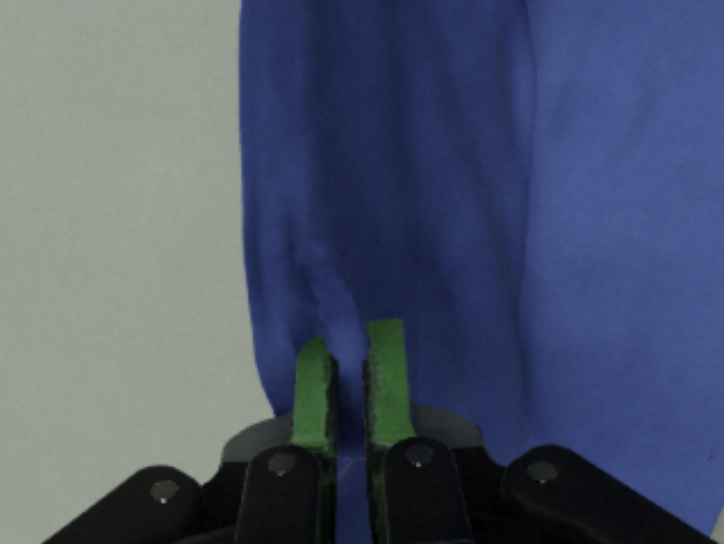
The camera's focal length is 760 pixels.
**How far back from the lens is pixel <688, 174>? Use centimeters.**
35.9 centimeters

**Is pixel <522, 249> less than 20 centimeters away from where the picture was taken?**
Nope

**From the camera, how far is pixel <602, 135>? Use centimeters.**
35.4 centimeters

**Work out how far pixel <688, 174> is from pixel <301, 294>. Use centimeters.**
28.1 centimeters

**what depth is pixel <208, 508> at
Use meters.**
0.117 meters

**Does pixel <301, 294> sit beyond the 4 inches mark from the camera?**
Yep

